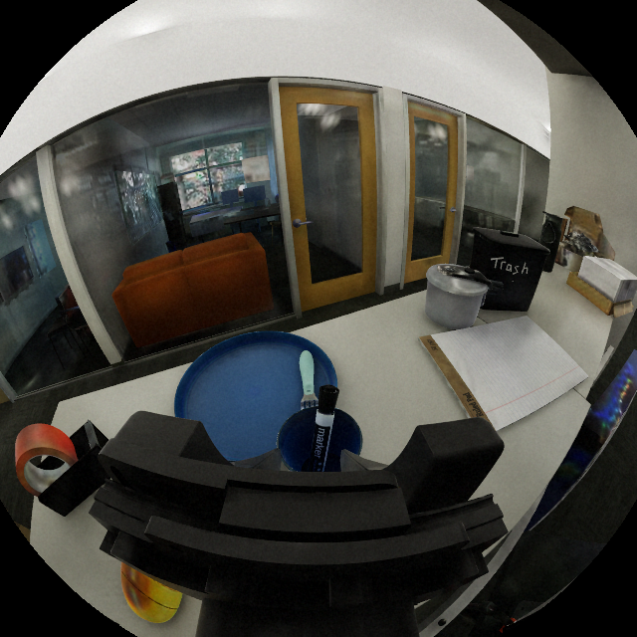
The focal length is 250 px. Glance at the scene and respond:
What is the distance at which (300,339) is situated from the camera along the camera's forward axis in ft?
1.388

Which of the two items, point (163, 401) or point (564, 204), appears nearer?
point (163, 401)

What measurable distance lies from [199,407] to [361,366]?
255mm

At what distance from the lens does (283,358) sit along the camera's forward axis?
40.8 centimetres

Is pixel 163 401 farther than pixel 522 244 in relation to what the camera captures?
No

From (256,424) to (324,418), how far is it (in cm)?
13.5

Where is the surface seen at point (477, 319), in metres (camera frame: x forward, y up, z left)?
(0.462, -0.003, -0.336)

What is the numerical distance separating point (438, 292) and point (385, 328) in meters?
0.121

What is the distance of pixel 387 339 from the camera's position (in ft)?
1.429

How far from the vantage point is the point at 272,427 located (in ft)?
0.980

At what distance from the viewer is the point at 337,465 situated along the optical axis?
0.252 metres

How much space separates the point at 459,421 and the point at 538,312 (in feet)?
2.197

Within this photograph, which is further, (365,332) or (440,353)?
(365,332)

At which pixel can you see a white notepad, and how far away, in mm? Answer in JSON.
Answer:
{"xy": [493, 380], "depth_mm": 319}

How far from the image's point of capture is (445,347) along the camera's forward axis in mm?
395

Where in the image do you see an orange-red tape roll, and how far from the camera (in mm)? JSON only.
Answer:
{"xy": [81, 452], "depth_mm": 211}

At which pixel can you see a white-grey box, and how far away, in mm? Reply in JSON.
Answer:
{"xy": [595, 273], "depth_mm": 450}

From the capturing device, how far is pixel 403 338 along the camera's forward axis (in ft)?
1.424

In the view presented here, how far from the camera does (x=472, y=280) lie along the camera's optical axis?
409 millimetres

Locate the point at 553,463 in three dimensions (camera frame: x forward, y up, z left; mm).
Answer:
(186, -190, -308)

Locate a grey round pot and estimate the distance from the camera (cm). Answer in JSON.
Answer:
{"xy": [437, 306], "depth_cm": 43.8}
